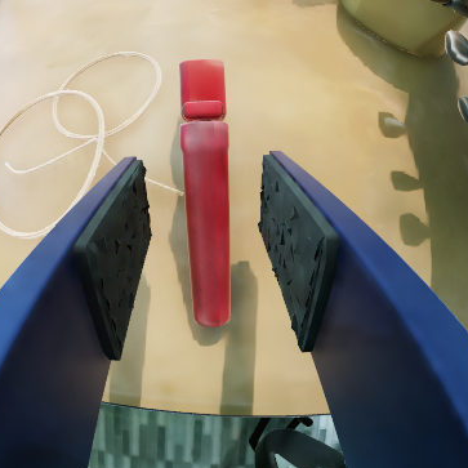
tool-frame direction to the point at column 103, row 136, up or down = up
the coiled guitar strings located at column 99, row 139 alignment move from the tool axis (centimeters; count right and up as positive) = [-4.6, 1.1]
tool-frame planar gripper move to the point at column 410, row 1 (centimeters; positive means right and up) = [12.0, 9.9]
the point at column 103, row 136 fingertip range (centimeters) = 6.8
